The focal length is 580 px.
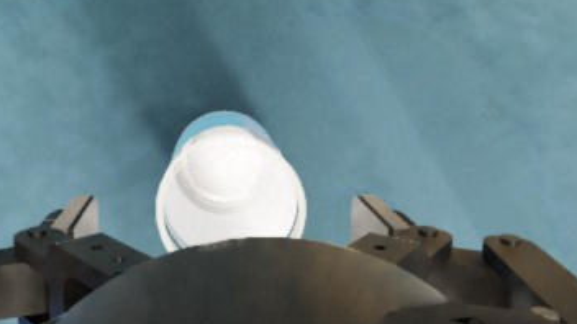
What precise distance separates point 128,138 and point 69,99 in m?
0.038

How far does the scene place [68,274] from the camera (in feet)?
0.398

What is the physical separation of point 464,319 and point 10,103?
0.318 metres

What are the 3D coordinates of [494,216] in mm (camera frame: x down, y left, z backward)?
(29, -110, -342)

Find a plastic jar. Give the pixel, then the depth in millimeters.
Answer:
(235,190), 229 millimeters

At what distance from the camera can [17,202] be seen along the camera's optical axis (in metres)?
0.306

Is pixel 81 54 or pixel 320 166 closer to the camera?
pixel 81 54

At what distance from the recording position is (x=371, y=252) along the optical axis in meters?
0.130

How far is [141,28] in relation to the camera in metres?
0.297

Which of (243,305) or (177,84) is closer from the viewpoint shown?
(243,305)

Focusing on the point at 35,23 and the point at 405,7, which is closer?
the point at 35,23

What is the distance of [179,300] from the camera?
0.059m

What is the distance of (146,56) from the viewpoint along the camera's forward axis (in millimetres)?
300

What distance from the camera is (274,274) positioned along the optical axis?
2.50 inches

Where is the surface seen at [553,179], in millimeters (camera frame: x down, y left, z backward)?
(8, -141, -342)

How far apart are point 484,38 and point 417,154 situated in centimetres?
7.0

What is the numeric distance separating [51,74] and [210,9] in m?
0.092

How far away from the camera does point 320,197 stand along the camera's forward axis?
0.328 metres
